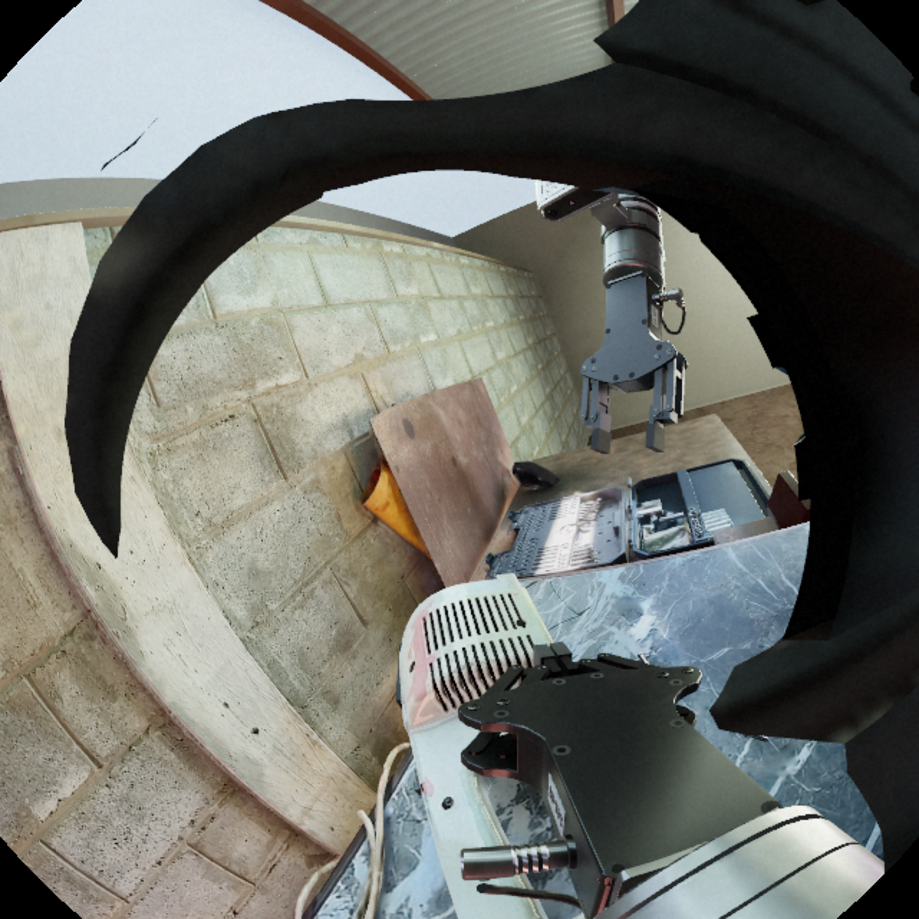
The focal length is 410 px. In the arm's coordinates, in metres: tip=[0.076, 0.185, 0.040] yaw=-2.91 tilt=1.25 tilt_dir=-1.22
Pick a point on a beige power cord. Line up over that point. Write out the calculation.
Beige power cord: pixel (375, 845)
Where the gripper would land: (559, 691)
Error right in the image ≈ -0.144 m
Error up in the image ≈ -0.042 m
Image right, in the arm's axes = (cos(yaw), sin(yaw)) = (cos(-2.91), sin(-2.91)) = (-0.973, -0.230)
Image up, in the arm's axes = (-sin(yaw), cos(yaw)) = (0.230, -0.973)
Move = error right × image right + error up × image up = -0.144 × (-0.973, -0.230) + (-0.042) × (0.230, -0.973) = (0.130, 0.074) m
Target = tip + move = (0.076, 0.185) + (0.130, 0.074) = (0.206, 0.259) m
Length of the move = √(0.130² + 0.074²) = 0.150 m
Lined up to begin with (within 0.02 m)? 0.150 ≥ 0.02, so no
